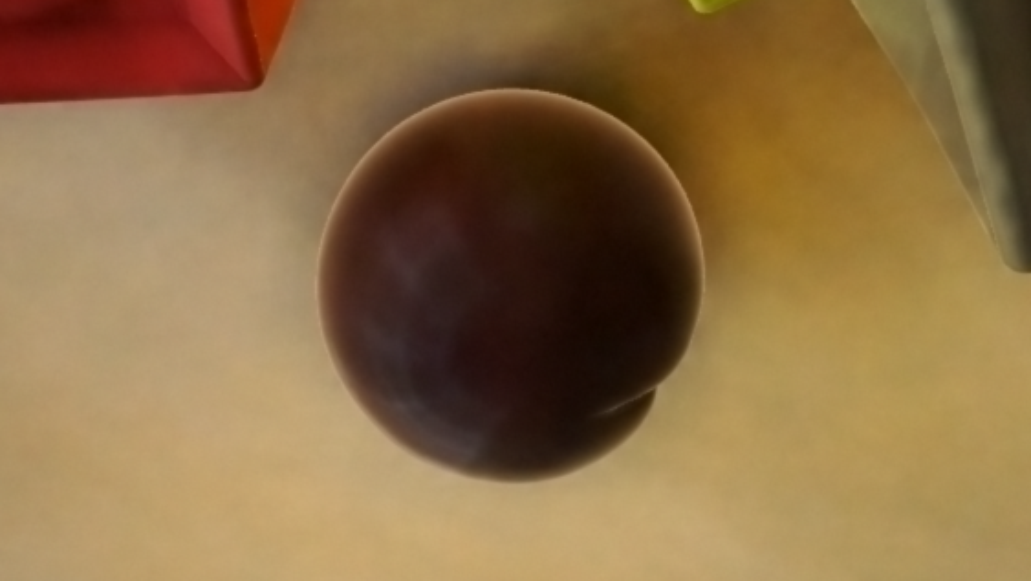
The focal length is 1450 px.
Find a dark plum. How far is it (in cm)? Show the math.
Position in the image: (493, 330)
Endpoints: (403, 452), (609, 114)
Size in the image = sqrt((609 - 403)^2 + (452 - 114)^2) = 396 px
Real size: about 5.1 cm
Depth = focal length * real size / size in the image = 1450 * 5.1 / 396 = 18.7 cm
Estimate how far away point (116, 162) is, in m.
0.219
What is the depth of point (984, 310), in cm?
23.4
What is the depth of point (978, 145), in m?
0.095
